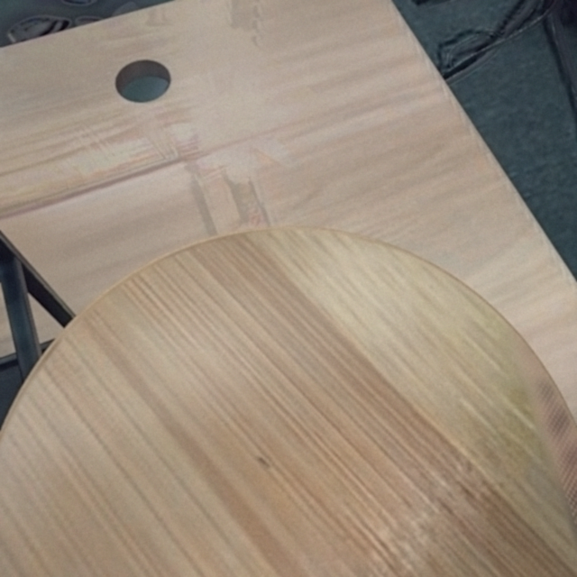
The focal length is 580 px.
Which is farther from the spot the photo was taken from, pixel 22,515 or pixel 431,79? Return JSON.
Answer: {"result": "pixel 431,79"}
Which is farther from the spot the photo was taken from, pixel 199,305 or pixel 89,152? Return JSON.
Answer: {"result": "pixel 89,152"}
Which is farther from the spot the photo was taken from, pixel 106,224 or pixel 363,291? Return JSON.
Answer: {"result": "pixel 106,224"}
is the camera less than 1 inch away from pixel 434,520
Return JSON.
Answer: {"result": false}
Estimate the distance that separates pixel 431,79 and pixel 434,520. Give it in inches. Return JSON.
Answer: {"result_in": 20}
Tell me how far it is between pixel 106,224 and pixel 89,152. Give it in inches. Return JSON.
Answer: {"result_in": 3}
